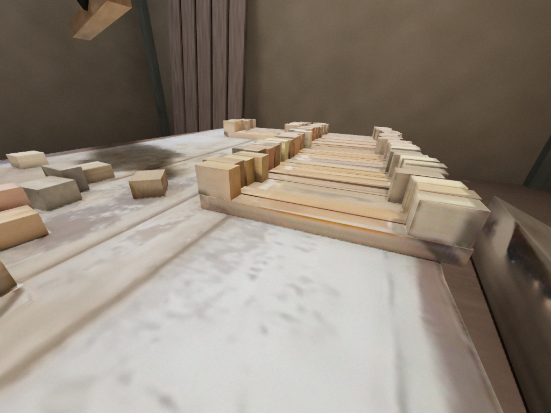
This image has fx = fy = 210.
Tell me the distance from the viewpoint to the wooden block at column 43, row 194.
15.8 cm.

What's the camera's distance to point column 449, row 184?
13.6 cm.

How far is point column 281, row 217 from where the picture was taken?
14.7 cm.

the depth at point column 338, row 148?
35.9 cm.

